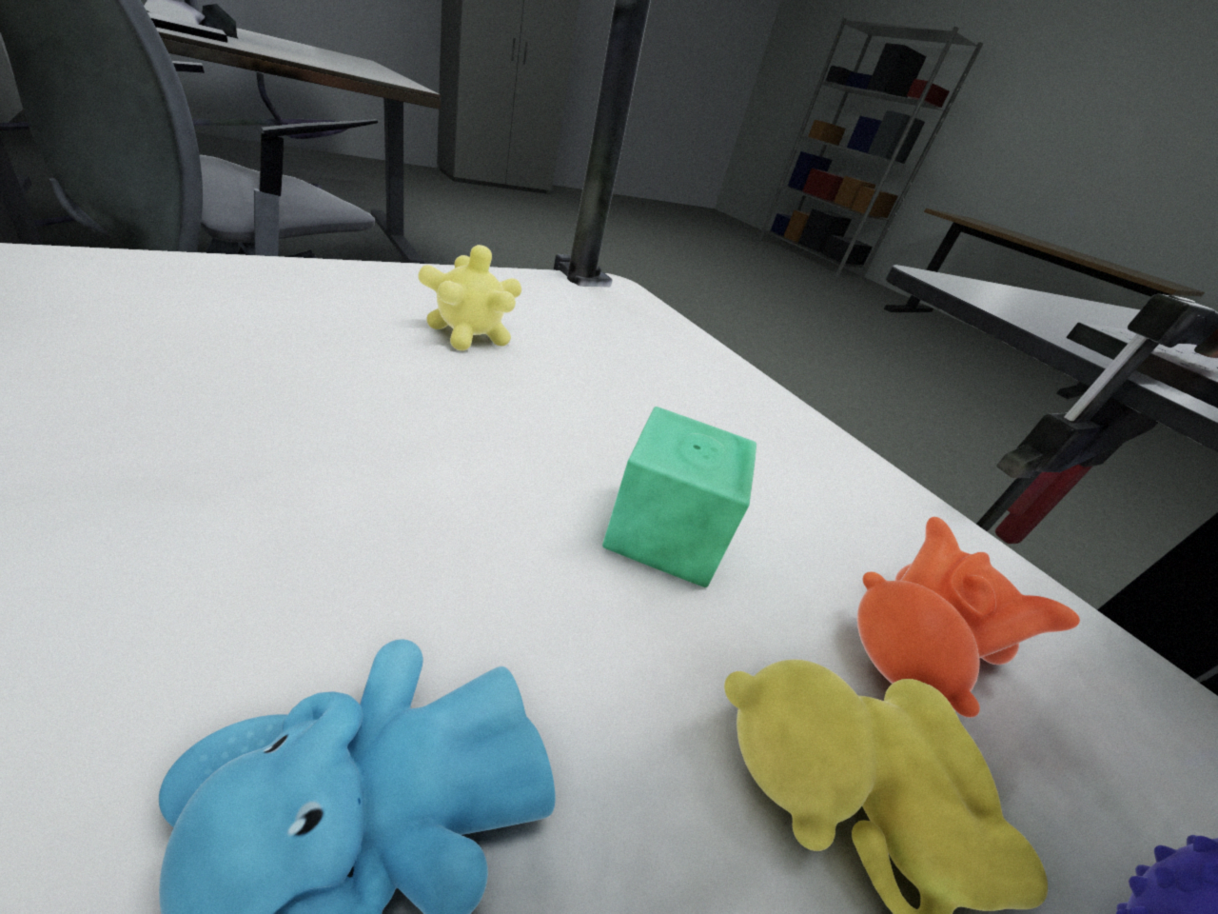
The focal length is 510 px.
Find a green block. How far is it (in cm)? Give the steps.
Location: (677, 525)
Edges: (655, 568), (710, 425)
Size in pixels = √((710 − 655)² + (568 − 425)²) = 153 px
True size ≈ 7.4 cm
Distance from the camera = focal length × true size / size in pixels = 510 × 7.4 / 153 = 24.7 cm
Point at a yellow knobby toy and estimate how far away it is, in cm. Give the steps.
Location: (479, 307)
Edges: (437, 306), (521, 289)
Size in pixels = √((521 − 437)² + (306 − 289)²) = 86 px
True size ≈ 6.4 cm
Distance from the camera = focal length × true size / size in pixels = 510 × 6.4 / 86 = 38.0 cm
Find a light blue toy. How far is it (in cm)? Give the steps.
Location: (372, 799)
Edges: (164, 776), (552, 776)
Size in pixels = 552 − 164 = 388 px
True size ≈ 9.7 cm
Distance from the camera = focal length × true size / size in pixels = 510 × 9.7 / 388 = 12.8 cm
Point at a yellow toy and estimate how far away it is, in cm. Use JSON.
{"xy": [899, 743], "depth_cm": 16.2}
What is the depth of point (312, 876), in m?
0.11
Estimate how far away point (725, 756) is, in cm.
18.0
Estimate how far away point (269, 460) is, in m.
0.24
